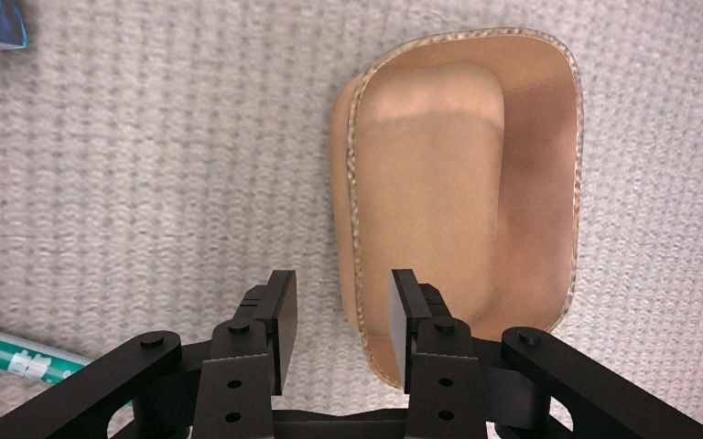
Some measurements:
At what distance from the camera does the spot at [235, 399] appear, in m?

0.081

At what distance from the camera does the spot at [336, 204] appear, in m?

0.261

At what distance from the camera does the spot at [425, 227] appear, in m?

0.282

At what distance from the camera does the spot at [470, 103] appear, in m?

0.272

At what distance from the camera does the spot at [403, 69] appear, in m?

0.257

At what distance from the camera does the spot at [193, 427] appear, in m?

0.075

